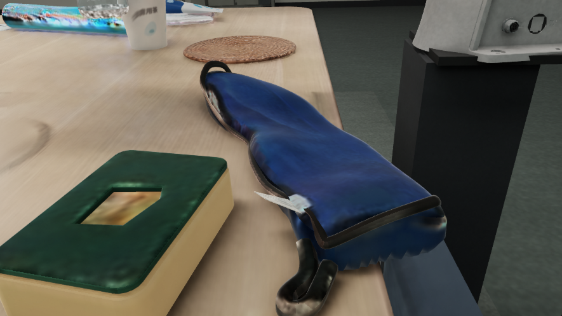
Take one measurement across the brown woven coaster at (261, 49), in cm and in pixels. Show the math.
True span ~ 15.5 cm
Opposite edges: (182, 52), (296, 47)
Span in pixels = sqrt((296 - 182)**2 + (52 - 47)**2) = 114 px
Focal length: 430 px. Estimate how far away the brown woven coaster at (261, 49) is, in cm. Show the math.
Depth = focal length * true span / span in pixels = 430 * 15.5 / 114 = 58.5 cm
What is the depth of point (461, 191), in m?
0.63
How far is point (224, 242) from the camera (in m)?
0.23
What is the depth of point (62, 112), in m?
0.41
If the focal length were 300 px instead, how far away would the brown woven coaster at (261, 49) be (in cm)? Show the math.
Depth = focal length * true span / span in pixels = 300 * 15.5 / 114 = 40.8 cm
